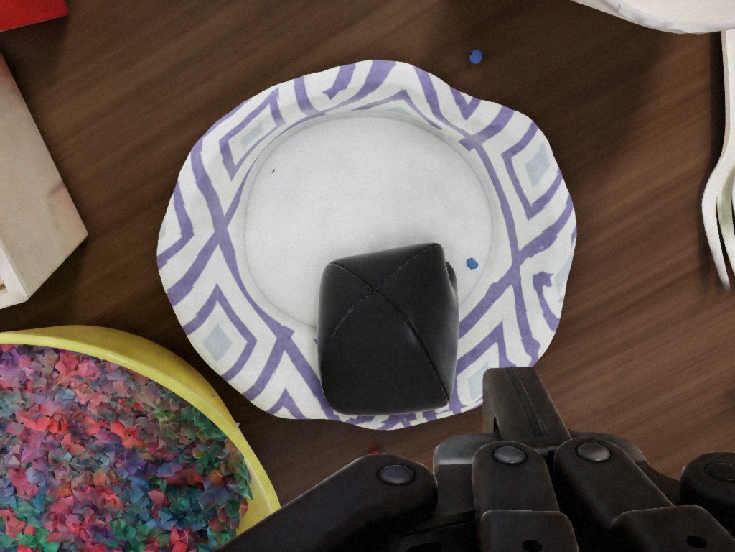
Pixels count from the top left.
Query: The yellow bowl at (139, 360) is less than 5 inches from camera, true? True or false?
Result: false
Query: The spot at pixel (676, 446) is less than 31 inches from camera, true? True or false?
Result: true
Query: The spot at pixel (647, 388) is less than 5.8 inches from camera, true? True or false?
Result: false
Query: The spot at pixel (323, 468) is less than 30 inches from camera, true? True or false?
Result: true
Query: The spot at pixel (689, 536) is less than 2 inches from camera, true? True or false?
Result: false
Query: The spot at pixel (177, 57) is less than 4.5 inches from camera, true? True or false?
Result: false
